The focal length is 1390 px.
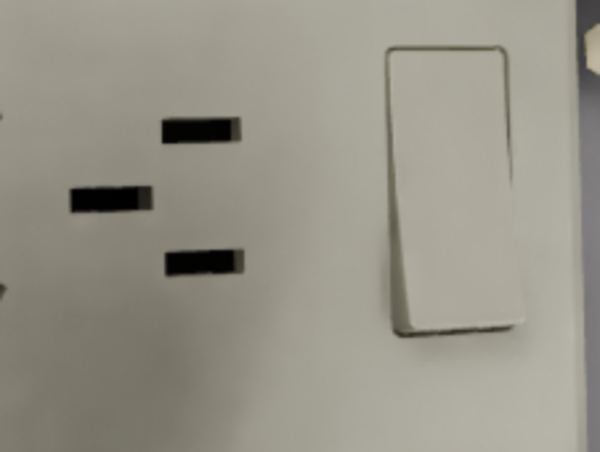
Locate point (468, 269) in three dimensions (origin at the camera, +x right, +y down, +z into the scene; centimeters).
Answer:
(1.7, 0.4, 14.1)

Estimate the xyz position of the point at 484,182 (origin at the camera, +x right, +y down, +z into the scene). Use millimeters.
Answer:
(19, -4, 143)

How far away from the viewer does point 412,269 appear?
13.9cm

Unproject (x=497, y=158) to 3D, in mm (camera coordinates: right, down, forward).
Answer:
(20, -7, 143)

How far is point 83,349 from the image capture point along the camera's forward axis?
13.0 centimetres

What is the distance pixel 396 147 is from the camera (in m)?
0.140

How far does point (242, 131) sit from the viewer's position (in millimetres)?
135

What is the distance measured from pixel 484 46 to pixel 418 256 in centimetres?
2.3

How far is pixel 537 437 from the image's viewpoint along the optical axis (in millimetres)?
146

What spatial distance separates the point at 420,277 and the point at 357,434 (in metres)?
0.017

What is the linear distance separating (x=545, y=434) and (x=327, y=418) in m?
0.024

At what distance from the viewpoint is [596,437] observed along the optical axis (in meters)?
0.181

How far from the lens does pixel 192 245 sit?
0.436 ft

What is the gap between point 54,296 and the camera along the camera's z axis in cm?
12.8

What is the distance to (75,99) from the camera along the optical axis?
12.9 cm
